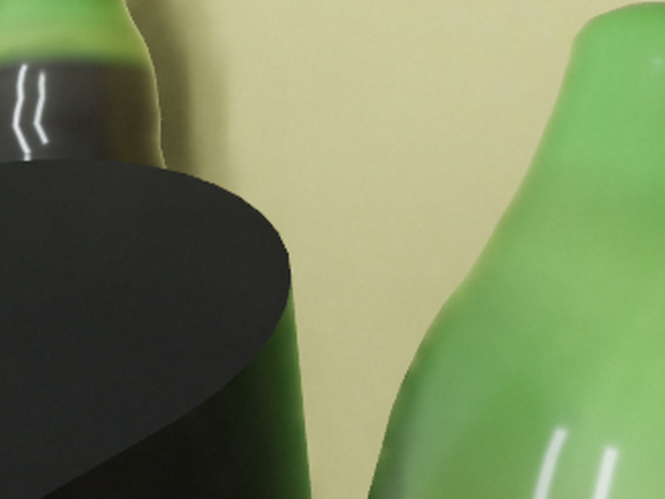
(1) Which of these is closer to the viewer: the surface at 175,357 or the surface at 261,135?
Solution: The surface at 175,357.
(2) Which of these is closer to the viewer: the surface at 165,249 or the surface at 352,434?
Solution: The surface at 165,249.
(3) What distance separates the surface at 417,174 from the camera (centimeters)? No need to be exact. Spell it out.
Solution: Nineteen centimetres.
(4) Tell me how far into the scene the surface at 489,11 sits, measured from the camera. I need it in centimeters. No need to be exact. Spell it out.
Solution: Eighteen centimetres.
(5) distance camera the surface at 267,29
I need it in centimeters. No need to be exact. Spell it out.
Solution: Twenty-one centimetres.
